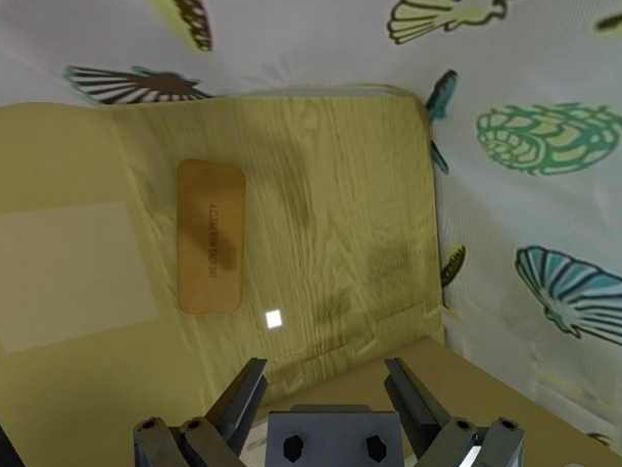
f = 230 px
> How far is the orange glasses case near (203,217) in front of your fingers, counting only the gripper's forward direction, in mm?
~62 mm
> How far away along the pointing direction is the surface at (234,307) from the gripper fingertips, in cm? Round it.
~8 cm
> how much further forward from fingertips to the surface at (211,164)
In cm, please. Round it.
~6 cm
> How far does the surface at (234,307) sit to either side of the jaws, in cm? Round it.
left by 10 cm
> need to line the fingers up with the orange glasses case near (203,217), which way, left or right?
left
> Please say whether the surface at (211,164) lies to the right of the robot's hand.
no
